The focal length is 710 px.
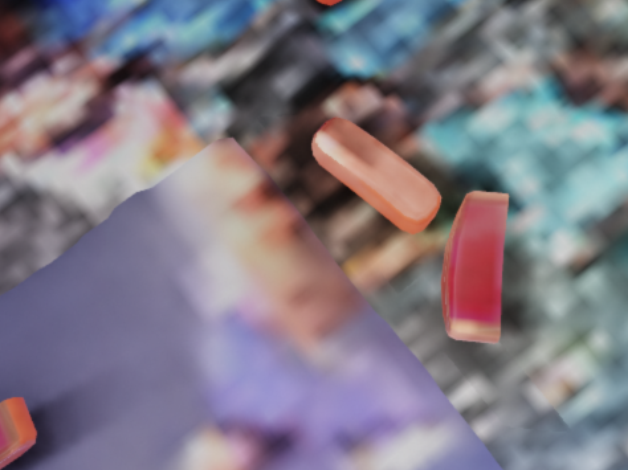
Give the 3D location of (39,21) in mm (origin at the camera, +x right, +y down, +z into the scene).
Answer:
(-72, -56, 185)

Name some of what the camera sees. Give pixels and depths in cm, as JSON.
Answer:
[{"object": "small rounded oblong block", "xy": [387, 182], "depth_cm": 15.7}, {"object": "small curved block", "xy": [471, 302], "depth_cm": 15.1}]

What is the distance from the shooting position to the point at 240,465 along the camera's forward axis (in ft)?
0.54

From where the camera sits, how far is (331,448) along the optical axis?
0.538 ft

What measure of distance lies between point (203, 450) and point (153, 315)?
0.03 m

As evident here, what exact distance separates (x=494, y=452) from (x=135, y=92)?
12.2 centimetres

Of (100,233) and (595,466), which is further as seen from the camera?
(100,233)

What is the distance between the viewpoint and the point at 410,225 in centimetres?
15.9

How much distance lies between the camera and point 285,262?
0.570 feet

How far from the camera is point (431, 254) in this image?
167 millimetres

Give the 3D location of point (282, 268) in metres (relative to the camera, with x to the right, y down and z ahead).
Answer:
(-0.008, 0.008, 0.174)

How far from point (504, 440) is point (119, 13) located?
141 millimetres

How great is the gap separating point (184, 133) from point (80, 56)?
3.4 centimetres

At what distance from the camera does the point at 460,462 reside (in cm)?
16.2

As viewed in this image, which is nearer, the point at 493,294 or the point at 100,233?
the point at 493,294

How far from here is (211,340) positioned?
17.1cm

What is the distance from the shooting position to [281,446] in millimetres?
165
